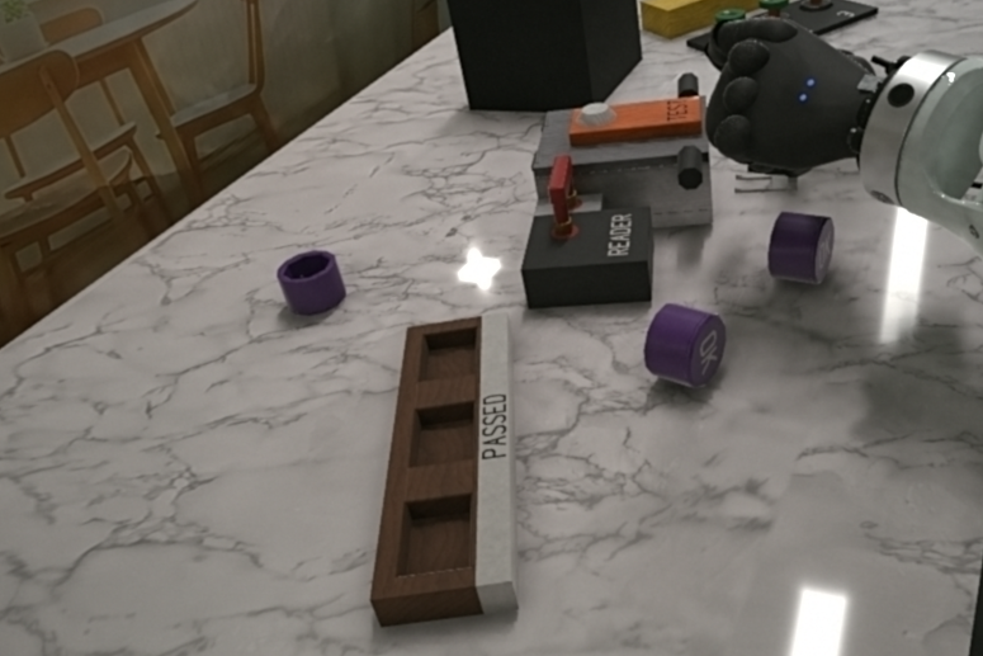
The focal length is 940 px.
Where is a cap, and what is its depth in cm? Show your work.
Pixel: (299, 286)
Opposite edges: (283, 293), (341, 273)
Size in pixels = √((341 - 283)² + (293 - 273)²) = 61 px
True size ≈ 4.4 cm
Depth = focal length × true size / size in pixels = 940 × 4.4 / 61 = 67.8 cm
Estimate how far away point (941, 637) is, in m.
0.404
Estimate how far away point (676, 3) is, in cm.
104.7
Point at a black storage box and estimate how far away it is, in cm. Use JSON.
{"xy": [554, 38], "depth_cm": 88.7}
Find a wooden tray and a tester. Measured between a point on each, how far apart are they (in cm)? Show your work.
Wooden tray: pixel (462, 503), depth ≈ 49.4 cm
Tester: pixel (617, 161), depth ≈ 69.2 cm
Offset in the image plane ≈ 23.7 cm
Depth offset = 69.2 - 49.4 = 19.8 cm
Straight-line distance = √(offset in the image plane² + depth offset²) = √(23.7² + 19.8²) = 30.9 cm
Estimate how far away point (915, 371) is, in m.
0.544
